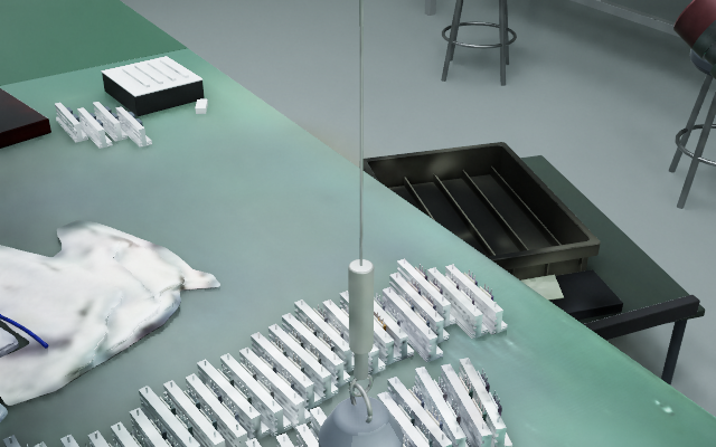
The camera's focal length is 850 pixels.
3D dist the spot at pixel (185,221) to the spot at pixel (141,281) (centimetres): 16
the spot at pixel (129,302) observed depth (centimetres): 89
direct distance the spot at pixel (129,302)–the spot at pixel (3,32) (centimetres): 102
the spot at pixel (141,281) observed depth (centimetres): 92
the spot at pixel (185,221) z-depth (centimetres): 106
